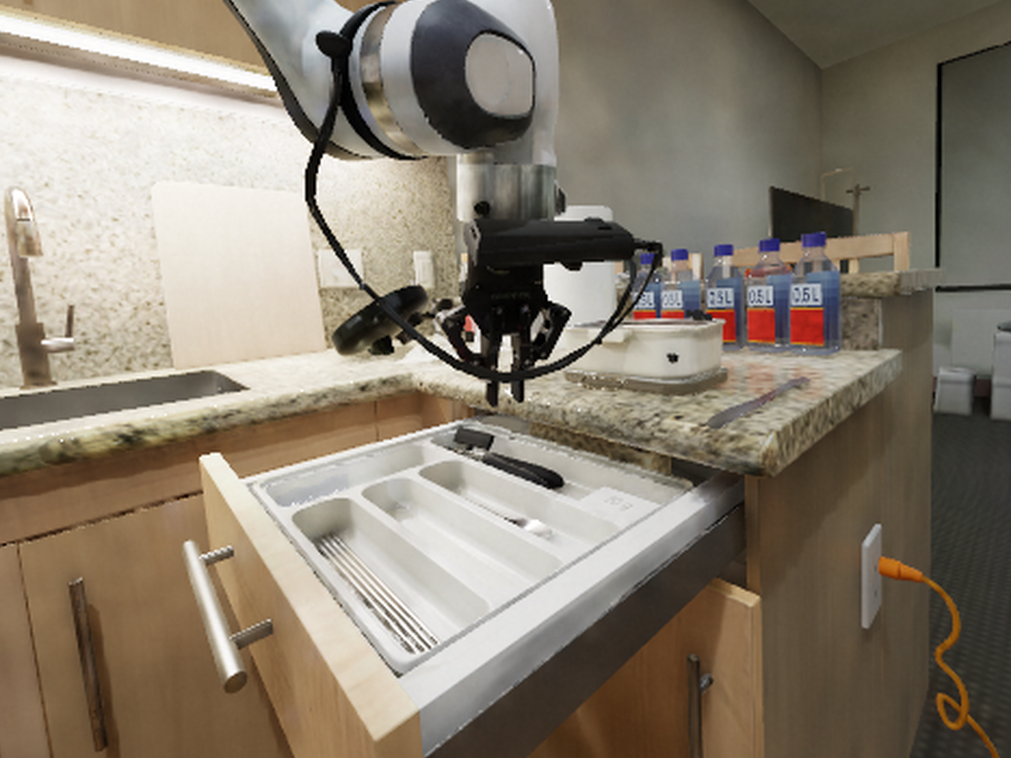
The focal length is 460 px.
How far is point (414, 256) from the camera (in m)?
1.429
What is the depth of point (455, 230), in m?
1.554
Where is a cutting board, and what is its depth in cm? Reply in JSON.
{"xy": [208, 256], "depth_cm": 105.4}
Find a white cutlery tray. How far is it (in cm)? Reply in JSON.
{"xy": [423, 507], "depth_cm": 48.8}
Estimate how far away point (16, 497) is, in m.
0.491
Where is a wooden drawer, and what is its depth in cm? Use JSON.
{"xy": [382, 754], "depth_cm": 17.3}
